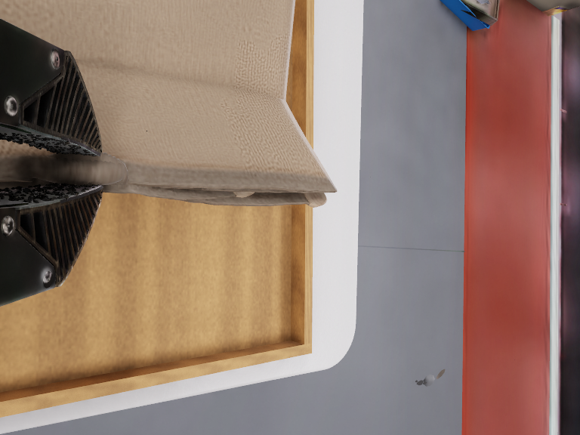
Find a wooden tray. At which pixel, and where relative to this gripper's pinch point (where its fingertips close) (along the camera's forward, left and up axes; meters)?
[299,273], offset (0.200, -0.087, -0.063)

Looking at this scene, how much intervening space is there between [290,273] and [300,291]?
1.8 centimetres

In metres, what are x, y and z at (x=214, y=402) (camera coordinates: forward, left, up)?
(1.278, 0.192, -0.471)

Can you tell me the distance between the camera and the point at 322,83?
0.44m

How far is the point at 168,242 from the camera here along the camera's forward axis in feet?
1.10

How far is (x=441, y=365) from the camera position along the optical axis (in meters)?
1.93

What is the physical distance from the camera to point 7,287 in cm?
12.9

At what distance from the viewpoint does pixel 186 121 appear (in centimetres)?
25.8

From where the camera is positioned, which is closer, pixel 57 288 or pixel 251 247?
pixel 57 288

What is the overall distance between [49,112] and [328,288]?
1.083 feet

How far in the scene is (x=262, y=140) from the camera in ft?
0.92

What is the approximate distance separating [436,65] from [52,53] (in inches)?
78.30

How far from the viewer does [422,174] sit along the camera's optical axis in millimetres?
1875

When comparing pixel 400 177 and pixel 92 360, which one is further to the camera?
pixel 400 177

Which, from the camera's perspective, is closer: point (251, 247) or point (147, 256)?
point (147, 256)

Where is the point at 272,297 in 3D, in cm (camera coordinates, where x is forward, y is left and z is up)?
(39.2, 1.4, -6.2)

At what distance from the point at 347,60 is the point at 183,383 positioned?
310mm

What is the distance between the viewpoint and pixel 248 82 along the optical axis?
0.30m
